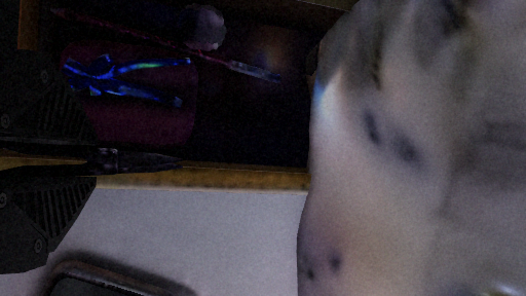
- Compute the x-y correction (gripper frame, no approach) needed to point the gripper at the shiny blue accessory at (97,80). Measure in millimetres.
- Left 35 mm, up 58 mm
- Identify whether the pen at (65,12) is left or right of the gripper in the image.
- Left
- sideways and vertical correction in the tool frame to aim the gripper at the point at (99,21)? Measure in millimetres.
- Left 44 mm, up 110 mm
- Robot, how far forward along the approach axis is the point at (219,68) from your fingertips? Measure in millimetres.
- 202 mm
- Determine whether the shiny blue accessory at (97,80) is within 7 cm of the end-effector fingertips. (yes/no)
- No
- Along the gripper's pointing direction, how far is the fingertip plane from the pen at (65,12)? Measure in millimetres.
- 139 mm
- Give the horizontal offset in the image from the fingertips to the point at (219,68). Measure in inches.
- Right 1.8 in
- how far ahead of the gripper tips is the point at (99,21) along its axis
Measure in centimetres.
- 14.9 cm
